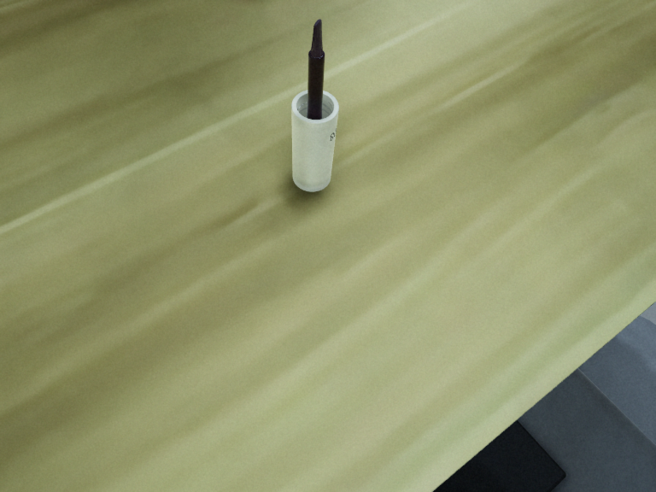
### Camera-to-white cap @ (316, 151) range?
0.218 m

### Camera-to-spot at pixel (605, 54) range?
0.296 m

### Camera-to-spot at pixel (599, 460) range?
0.729 m

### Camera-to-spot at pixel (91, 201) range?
0.232 m

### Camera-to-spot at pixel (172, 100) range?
0.263 m

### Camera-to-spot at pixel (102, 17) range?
0.289 m

